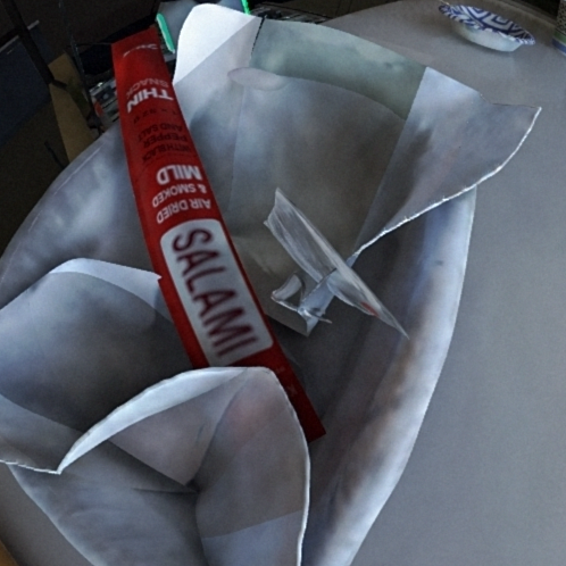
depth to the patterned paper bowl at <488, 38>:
28 cm
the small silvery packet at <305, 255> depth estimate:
8 cm
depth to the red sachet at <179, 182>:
10 cm
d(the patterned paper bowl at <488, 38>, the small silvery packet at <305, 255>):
47 cm
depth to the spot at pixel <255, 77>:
12 cm
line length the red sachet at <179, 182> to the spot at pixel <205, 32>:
8 cm
